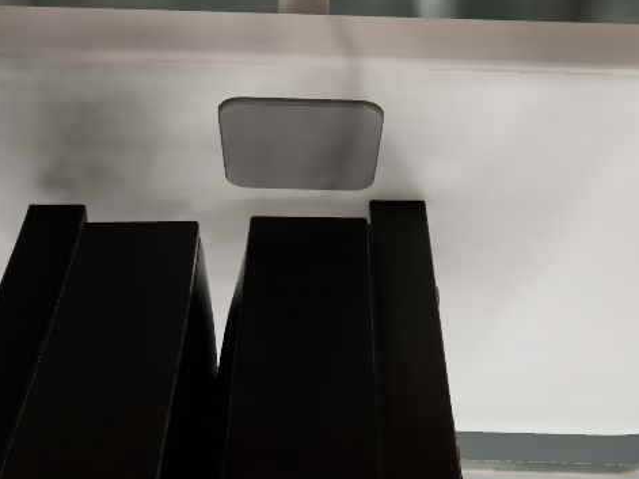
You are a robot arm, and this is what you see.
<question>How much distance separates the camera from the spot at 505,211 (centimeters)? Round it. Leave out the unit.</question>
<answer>9</answer>
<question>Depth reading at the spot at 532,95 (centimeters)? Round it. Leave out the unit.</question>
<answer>7</answer>
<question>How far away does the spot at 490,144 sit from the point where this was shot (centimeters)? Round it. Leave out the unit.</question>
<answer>8</answer>
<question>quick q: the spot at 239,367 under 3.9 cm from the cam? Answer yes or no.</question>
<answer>No</answer>
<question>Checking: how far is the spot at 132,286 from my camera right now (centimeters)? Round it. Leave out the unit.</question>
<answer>8</answer>
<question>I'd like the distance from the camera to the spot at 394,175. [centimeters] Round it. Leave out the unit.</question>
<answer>9</answer>
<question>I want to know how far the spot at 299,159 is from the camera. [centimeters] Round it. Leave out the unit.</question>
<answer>8</answer>
